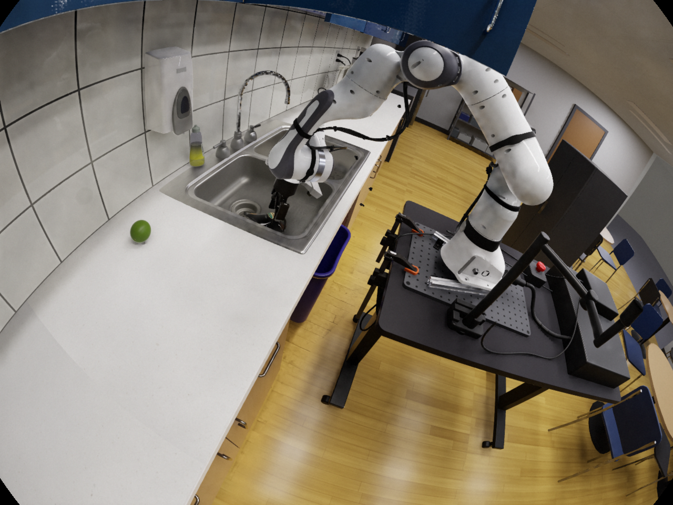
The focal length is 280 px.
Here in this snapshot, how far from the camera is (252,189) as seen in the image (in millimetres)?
1106

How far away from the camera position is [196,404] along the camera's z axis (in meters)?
0.419

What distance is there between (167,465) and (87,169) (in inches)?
27.84

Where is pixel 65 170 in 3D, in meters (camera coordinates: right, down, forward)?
(-0.659, -0.200, 0.428)

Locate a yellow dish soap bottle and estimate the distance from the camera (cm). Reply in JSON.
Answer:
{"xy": [194, 160], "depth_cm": 88.8}

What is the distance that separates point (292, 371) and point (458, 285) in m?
0.994

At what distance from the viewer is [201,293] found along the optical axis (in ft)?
1.919

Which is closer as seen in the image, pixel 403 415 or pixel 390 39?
pixel 403 415

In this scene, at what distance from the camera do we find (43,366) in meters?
0.324

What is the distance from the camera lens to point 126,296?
1.691 ft

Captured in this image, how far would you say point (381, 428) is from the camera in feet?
4.008

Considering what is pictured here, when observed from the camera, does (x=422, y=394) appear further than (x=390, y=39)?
No

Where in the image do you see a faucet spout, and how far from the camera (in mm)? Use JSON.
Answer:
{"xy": [254, 76], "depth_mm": 878}

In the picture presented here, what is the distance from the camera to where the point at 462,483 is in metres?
1.034

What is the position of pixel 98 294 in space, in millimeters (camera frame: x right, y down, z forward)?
(-568, 100, 492)

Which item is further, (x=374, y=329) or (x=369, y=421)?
(x=369, y=421)

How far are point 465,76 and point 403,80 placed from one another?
139mm

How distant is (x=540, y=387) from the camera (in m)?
1.055

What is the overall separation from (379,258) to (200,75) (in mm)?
927

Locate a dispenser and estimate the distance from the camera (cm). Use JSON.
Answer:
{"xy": [185, 124], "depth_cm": 68.2}
